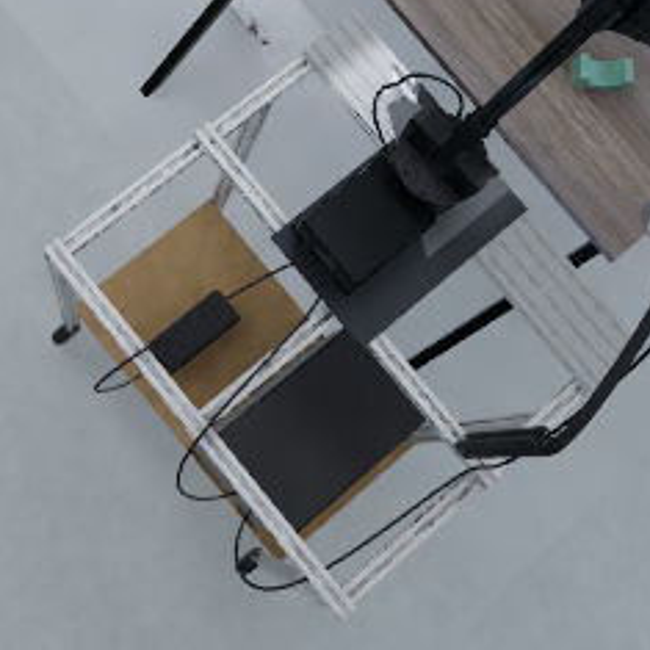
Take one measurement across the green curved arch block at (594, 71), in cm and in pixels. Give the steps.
Real size ≈ 6.9 cm
Edges: (569, 69), (633, 75)
Size in the image = √((633 - 569)² + (75 - 69)²) = 64 px
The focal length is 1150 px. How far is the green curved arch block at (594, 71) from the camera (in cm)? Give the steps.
Distance = focal length × real size / size in the image = 1150 × 6.9 / 64 = 124.0 cm
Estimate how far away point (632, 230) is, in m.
1.291
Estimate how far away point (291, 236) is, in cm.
124.8
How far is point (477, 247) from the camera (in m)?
1.267
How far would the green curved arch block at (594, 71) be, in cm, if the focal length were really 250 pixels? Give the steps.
Distance = focal length × real size / size in the image = 250 × 6.9 / 64 = 27.0 cm
